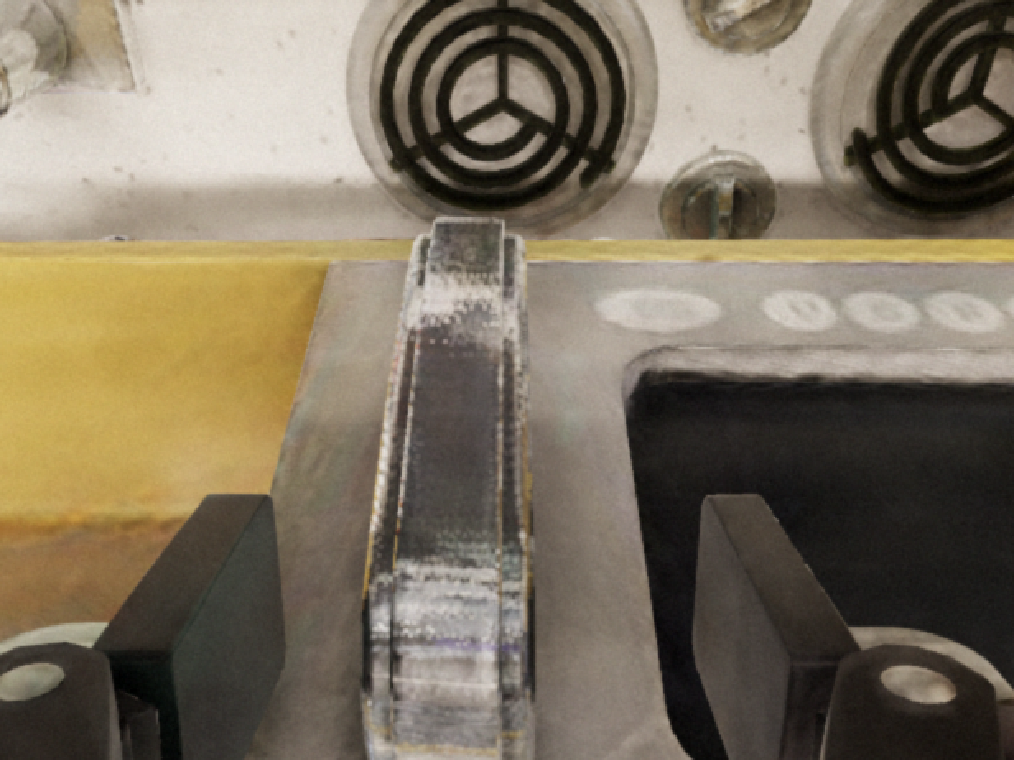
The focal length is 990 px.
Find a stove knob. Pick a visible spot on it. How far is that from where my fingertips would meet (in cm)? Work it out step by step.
Where the fingertips would meet: at (487, 545), depth ≈ 11.9 cm
Stove knob: at (721, 209), depth ≈ 45.0 cm
Ahead = object depth − fingertip depth = 45.0 − 11.9 = 33.1 cm
Right of the fingertips ≈ 9.8 cm
Down from the fingertips ≈ -12.8 cm
Total distance = √(ahead² + right² + down²) = √(33.1² + 9.8² + (-12.8)²) = 36.8 cm
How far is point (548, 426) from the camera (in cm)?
17.2
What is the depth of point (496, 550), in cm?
10.6
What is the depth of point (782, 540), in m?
0.099
